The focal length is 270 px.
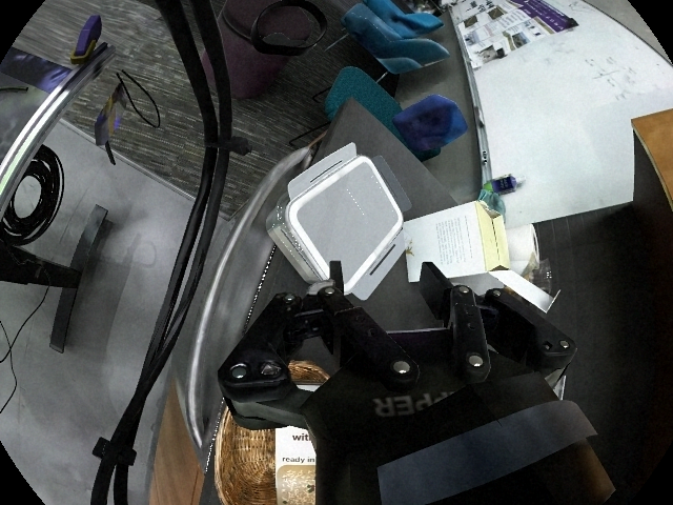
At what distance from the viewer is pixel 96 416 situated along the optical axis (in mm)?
606

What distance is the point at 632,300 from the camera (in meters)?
0.330

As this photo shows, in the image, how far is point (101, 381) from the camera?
0.667 meters

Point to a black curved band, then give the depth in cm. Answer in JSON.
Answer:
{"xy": [282, 46], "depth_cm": 79.4}

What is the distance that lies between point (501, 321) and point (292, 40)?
48.71 inches

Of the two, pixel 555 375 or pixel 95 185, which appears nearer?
pixel 555 375

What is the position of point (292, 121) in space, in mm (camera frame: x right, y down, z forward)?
(-261, -782, 1441)

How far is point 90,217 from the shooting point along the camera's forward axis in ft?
2.304

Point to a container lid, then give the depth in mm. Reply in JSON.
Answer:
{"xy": [357, 224], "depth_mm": 328}

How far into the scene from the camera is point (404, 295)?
467 millimetres

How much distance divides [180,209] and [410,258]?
98.4cm

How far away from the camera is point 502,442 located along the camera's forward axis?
2.8 cm

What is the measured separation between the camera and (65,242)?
0.659 m

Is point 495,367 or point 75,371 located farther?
point 75,371

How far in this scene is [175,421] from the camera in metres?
0.536

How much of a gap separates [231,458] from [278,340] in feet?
0.860

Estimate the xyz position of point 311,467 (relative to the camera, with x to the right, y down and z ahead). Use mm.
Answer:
(-27, 235, 223)

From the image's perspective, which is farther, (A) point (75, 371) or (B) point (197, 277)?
(A) point (75, 371)

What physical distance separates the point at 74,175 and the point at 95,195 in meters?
0.153

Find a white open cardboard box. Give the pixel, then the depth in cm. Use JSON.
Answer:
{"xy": [450, 230], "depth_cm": 41.1}
